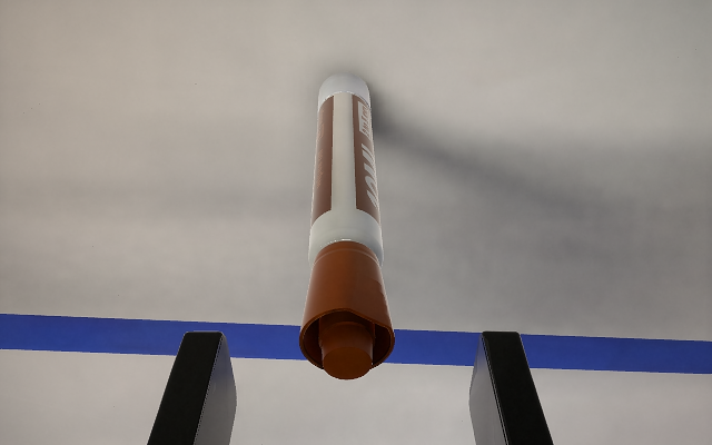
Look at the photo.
Prompt: I want the depth gap: how far behind the marker at (345,210) is the spot at (96,216)? A rough figure will do. Say it as you would aloud.
Response: Four inches.

Prompt: depth of the spot at (203,7)
A rough figure will do. Say it as you would aloud.
Response: Seven inches.

Prompt: From the camera, how far is the spot at (448,203)? A rough figure will do. Say it as you would aloud.
Response: Nine inches.

Prompt: From the camera, how far is the spot at (426,396)? A rough figure will do. Say it as you would aloud.
Response: Twelve inches.

Prompt: Estimate depth: the spot at (571,326). A rough figure will do. Say it as you would aloud.
Response: Eleven inches.

Prompt: how far between the spot at (203,7) and the marker at (345,210)
A rough figure will do. Say it as you would aloud.
Response: Four inches.

